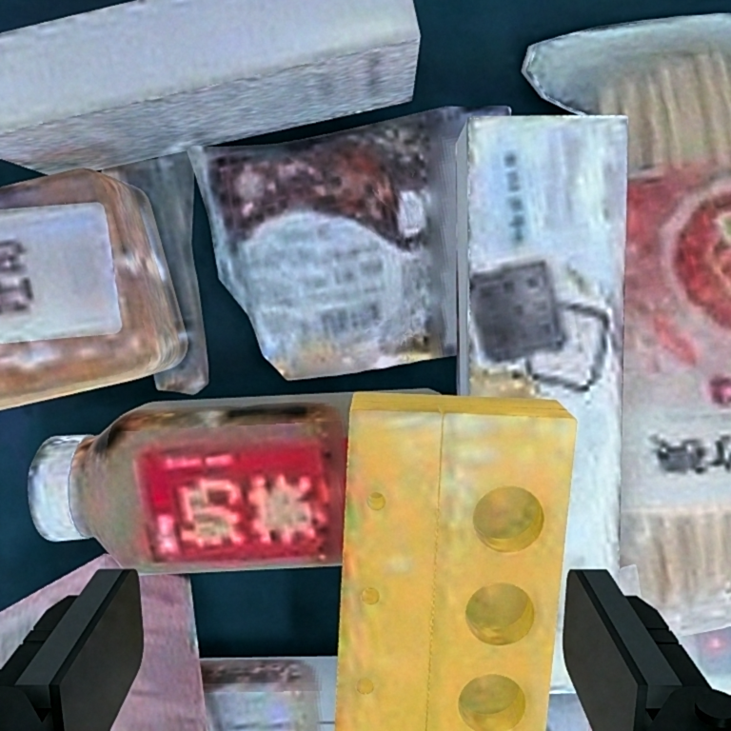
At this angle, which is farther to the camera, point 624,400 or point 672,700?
point 624,400

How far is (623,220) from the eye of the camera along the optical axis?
0.811ft

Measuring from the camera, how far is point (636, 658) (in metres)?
0.112

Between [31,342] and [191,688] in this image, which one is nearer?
[31,342]

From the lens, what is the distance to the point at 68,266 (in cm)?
24.5

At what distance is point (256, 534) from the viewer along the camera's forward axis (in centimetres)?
24.8

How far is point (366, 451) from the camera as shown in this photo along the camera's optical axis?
0.217 meters

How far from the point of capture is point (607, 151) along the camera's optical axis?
245mm

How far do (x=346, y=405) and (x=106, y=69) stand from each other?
133mm

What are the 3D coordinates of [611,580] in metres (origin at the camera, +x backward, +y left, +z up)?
(-0.135, -0.046, -0.040)

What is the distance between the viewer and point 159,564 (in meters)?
0.252

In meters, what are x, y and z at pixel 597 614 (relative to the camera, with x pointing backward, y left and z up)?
(-0.124, -0.040, -0.043)

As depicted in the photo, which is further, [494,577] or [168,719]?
[168,719]

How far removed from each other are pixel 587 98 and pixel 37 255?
0.209 metres

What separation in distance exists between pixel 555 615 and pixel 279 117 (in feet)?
0.663

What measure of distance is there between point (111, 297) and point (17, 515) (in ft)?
0.420

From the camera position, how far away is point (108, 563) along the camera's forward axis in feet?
0.862
